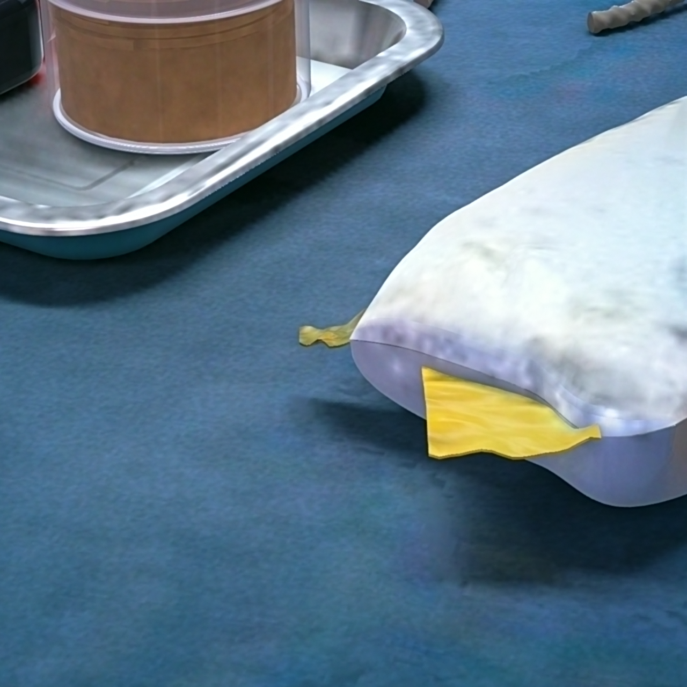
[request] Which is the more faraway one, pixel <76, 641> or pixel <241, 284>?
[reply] Pixel <241, 284>
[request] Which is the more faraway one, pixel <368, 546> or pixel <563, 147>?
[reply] Pixel <563, 147>
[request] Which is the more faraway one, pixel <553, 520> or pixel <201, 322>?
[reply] Pixel <201, 322>
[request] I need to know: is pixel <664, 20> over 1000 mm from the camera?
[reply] No
